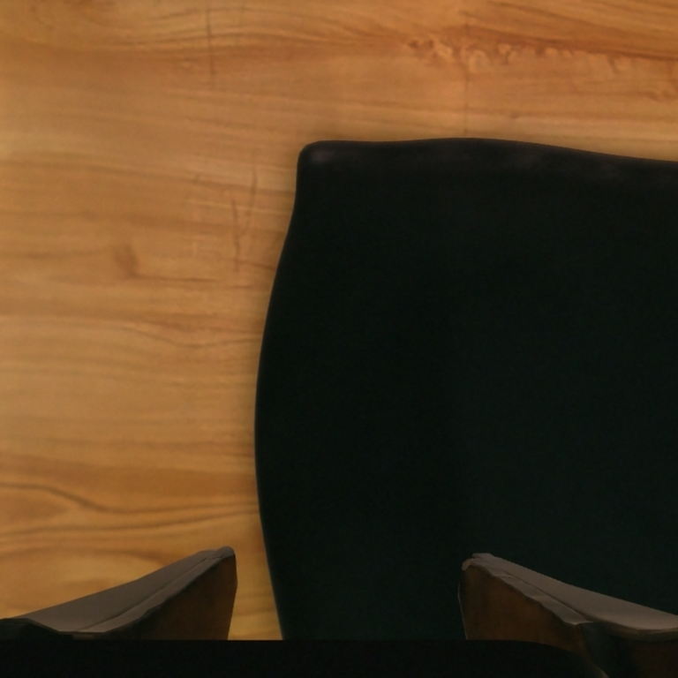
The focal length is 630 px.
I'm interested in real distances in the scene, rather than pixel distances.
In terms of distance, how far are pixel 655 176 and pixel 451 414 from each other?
88 millimetres

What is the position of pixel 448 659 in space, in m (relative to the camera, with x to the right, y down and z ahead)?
(0.004, 0.011, 0.021)

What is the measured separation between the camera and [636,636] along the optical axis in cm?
6.4

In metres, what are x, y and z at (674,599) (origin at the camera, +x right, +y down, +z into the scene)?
(0.091, 0.071, 0.171)

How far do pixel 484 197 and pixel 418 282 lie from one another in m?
0.03

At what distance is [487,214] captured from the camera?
17.0 cm

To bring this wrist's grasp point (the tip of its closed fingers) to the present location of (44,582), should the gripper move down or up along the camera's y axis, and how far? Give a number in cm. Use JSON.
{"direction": "down", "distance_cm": 1.9}

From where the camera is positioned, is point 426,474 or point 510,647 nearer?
point 510,647

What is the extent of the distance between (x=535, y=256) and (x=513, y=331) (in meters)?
0.02

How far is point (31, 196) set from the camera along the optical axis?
166 millimetres

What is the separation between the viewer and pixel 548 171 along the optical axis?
0.17 m

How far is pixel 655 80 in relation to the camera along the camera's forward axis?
18.4 cm

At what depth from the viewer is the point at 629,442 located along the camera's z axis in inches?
6.74

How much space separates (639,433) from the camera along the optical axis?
0.563ft

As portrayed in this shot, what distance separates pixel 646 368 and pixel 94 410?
0.15m

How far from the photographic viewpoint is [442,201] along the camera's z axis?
16.9 cm

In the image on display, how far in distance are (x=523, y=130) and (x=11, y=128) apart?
5.47 inches

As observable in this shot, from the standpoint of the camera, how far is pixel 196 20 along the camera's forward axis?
17.1 centimetres

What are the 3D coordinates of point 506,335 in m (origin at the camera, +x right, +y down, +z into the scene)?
(0.045, -0.001, 0.169)

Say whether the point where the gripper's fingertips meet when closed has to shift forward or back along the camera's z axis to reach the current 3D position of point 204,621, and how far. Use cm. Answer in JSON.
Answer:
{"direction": "back", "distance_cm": 2.4}

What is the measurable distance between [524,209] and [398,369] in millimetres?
55

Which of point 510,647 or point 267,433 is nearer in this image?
point 510,647

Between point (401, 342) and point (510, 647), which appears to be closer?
point (510, 647)

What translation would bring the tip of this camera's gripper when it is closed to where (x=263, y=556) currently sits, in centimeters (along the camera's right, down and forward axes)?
(-2.1, 1.4, 3.6)

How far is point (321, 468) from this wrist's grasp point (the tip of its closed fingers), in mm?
32
